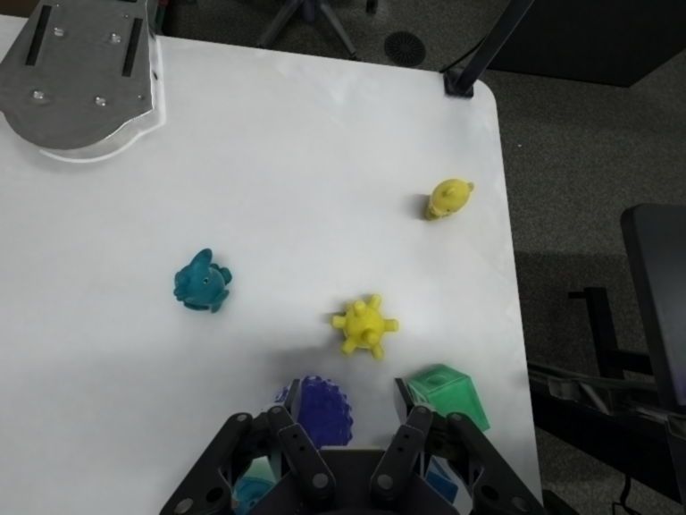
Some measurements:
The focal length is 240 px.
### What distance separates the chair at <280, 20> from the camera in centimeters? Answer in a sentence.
The chair at <280, 20> is at a depth of 101.5 centimetres.

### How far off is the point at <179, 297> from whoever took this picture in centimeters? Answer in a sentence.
Measured from the camera, the point at <179, 297> is 23.6 centimetres away.

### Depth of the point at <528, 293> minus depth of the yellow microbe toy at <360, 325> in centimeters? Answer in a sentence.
The depth of the point at <528, 293> exceeds that of the yellow microbe toy at <360, 325> by 77.8 centimetres.

